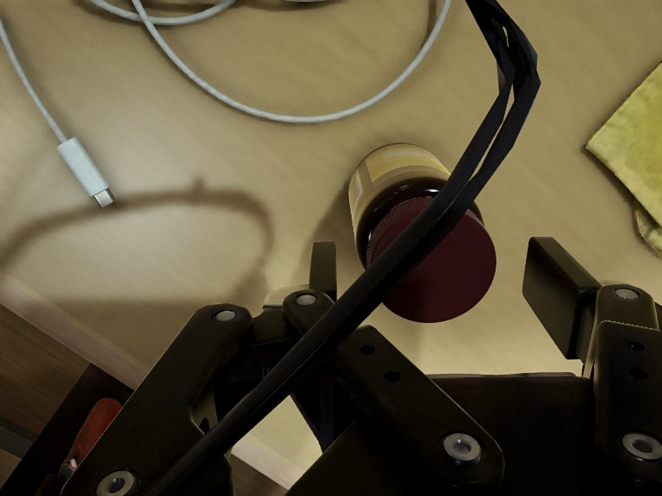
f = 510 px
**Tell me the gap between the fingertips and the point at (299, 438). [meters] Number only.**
0.179

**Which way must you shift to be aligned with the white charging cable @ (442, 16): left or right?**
right

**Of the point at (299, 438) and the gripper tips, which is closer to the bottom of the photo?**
the point at (299, 438)

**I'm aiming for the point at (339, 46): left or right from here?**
left

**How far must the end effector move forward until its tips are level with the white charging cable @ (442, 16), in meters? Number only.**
0.070

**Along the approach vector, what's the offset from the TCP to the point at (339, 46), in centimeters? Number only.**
8.0

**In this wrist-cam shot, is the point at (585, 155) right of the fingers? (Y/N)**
Y

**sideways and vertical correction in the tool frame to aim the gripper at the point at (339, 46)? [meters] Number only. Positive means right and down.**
-0.029, -0.065

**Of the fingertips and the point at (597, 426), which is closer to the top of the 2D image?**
the fingertips

